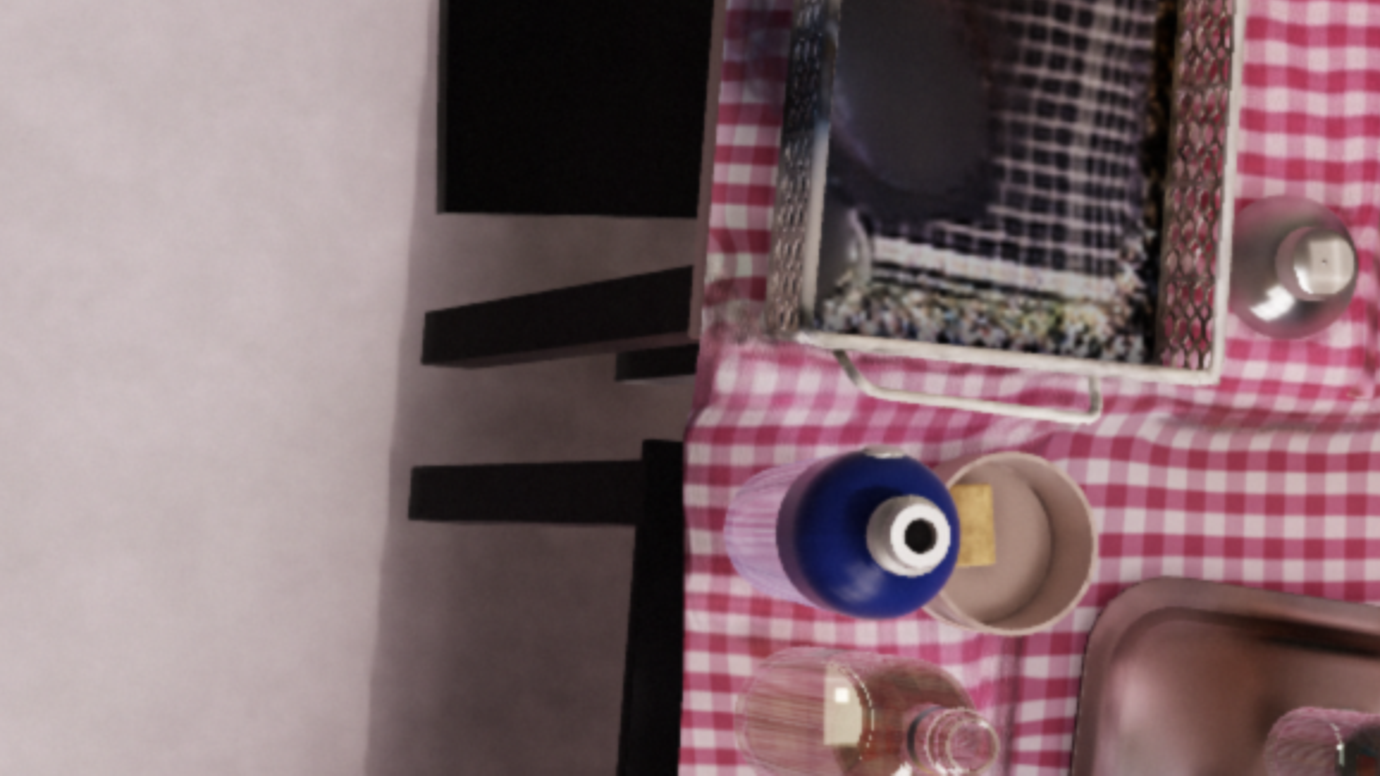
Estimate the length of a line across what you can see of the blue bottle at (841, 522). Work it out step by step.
Actual span ≈ 7.7 cm
Edge pixels: (841, 454), (841, 616)
Apparent span = 616 − 454 = 162 px
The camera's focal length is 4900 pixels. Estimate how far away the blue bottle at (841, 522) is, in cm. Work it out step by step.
Distance = focal length × actual span ÷ apparent span = 4900 × 7.7 ÷ 162 = 232.9 cm
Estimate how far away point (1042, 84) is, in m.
2.538
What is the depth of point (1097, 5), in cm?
255.1
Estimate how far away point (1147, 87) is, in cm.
255.3
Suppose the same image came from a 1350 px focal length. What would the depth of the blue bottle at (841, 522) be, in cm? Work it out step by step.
Distance = focal length × actual span ÷ apparent span = 1350 × 7.7 ÷ 162 = 64.2 cm
